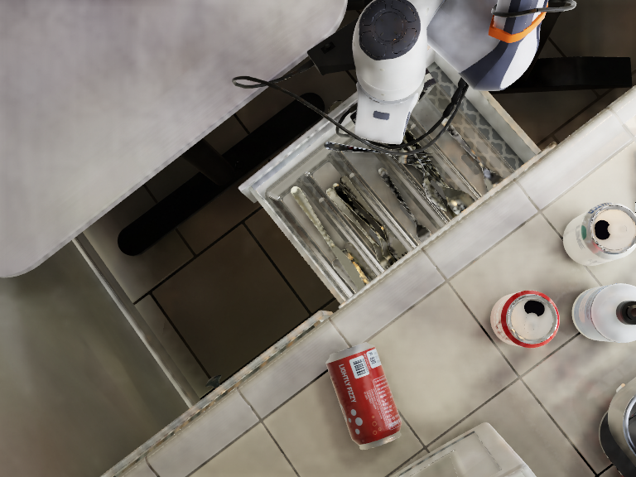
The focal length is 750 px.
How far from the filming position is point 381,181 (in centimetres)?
123.8

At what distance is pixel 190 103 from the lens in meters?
1.257

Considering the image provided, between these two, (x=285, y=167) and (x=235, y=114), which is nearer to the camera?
(x=285, y=167)

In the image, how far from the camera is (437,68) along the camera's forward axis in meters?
1.256

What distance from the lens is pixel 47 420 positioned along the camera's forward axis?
3.895 feet

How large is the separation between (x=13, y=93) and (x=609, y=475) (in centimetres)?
109.7

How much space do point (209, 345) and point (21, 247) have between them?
75.5cm

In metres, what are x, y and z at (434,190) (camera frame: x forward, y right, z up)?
(1.217, 0.188, 0.078)

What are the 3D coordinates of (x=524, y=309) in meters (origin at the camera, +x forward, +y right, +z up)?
(0.853, 0.234, -0.080)

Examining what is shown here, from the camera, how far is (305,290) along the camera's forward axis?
1.924 metres

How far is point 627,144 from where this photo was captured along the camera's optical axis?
0.978 metres

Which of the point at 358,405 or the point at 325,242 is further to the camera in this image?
the point at 325,242

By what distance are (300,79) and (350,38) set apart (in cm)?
99.6

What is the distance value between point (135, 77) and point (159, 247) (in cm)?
77.2

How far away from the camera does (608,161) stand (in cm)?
97.8

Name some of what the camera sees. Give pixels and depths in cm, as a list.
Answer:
- silver spoon (460, 201): 120.6 cm
- white can (607, 229): 85.3 cm
- silver utensil (431, 195): 121.1 cm
- drink can (527, 315): 85.2 cm
- silver knife (359, 285): 121.3 cm

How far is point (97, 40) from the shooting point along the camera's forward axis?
1.287m

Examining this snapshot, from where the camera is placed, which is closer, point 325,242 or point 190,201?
point 325,242
